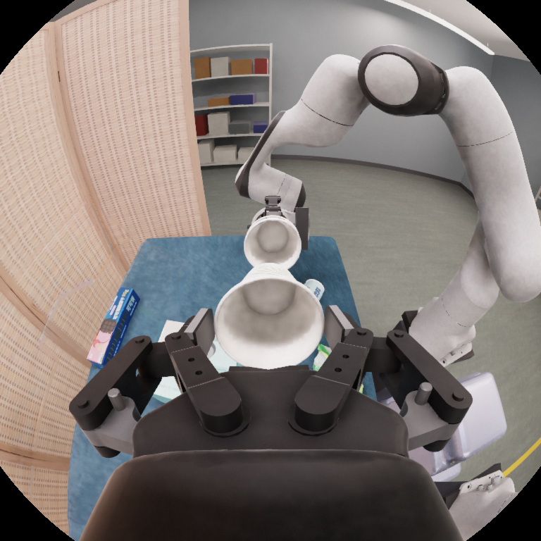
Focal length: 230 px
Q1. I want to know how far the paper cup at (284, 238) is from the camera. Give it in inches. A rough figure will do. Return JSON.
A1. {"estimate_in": 14}

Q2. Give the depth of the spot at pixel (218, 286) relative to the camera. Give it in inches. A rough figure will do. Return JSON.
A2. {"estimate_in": 25}

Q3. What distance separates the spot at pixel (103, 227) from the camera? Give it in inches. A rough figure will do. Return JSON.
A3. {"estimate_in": 33}

